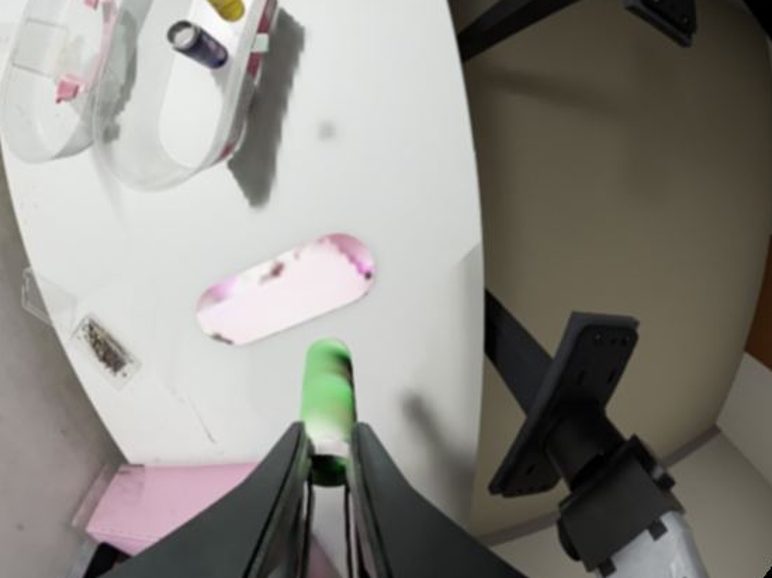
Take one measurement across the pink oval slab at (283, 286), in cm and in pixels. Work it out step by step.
True span: about 4.8 cm
Endpoints: (273, 258), (298, 323)
Span in the image = sqrt((298 - 273)^2 + (323 - 258)^2) = 70 px
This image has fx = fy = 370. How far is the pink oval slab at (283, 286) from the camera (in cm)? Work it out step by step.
Distance = focal length * true span / span in the image = 370 * 4.8 / 70 = 25.4 cm
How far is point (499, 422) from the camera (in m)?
1.284
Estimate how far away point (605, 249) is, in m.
1.060
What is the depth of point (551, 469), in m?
0.280
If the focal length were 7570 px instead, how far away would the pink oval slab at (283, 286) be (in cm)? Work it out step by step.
Distance = focal length * true span / span in the image = 7570 * 4.8 / 70 = 519.1 cm
